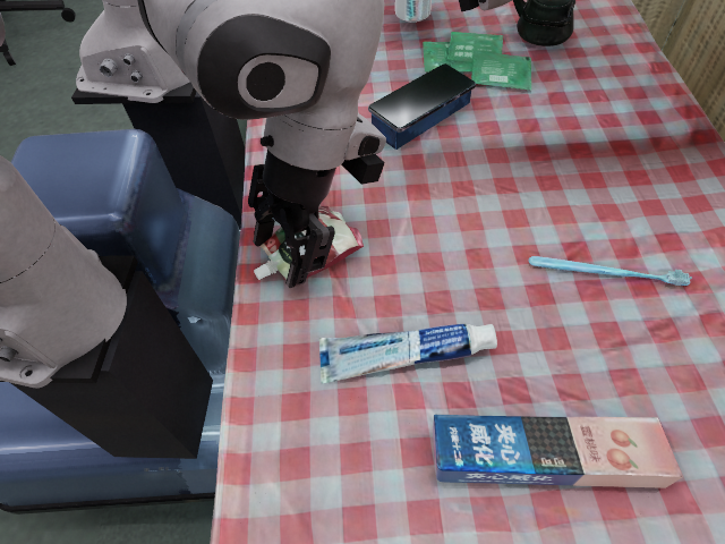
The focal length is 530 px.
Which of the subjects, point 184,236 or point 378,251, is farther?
point 184,236

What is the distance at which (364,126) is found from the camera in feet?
1.860

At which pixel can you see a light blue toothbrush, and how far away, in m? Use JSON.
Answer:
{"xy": [680, 279], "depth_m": 0.627}

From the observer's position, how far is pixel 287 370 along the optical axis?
59.9 cm

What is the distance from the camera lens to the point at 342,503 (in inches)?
20.25

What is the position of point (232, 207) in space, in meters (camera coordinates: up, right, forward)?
(0.135, -0.273, 1.124)

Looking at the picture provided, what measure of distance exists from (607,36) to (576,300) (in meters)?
0.576

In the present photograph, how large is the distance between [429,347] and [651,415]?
0.237 meters

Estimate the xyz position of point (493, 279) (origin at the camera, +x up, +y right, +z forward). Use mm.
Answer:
(-9, 161, 657)

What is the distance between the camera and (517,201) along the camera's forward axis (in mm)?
730

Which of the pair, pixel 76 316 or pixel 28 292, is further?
pixel 76 316

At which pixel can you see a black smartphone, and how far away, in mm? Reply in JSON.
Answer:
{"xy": [415, 95], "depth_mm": 798}

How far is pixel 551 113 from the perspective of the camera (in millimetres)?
832

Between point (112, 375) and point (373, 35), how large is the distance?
46.9 cm

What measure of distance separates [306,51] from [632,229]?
0.492 metres

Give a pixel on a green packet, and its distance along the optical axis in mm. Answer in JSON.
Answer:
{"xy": [476, 41], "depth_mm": 941}

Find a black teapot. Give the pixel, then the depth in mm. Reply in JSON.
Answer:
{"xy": [536, 25], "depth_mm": 915}

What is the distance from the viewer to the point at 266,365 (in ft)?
1.978

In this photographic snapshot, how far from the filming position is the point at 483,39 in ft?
3.103

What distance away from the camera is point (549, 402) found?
22.19 inches

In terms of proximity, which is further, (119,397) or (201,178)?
(201,178)
